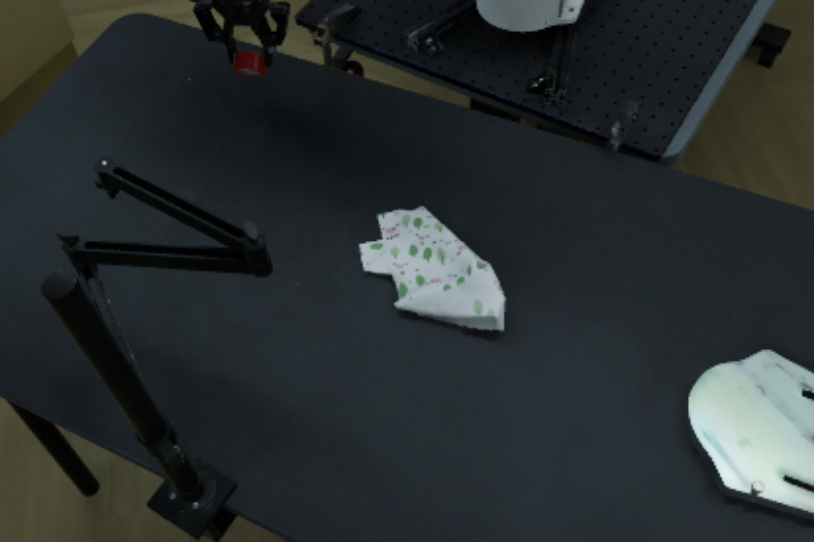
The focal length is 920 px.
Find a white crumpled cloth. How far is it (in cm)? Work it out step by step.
Position in the image: (414, 254)
Opposite edges: (408, 310), (464, 244)
Size in pixels = sqrt((464 - 408)^2 + (310 - 244)^2) = 87 px
Actual size ≈ 11.5 cm
Depth = focal length * actual size / size in pixels = 920 * 11.5 / 87 = 121.6 cm
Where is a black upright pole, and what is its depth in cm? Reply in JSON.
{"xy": [108, 354], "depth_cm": 79.6}
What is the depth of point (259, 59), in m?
1.370
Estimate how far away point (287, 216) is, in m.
1.305
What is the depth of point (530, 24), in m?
1.415
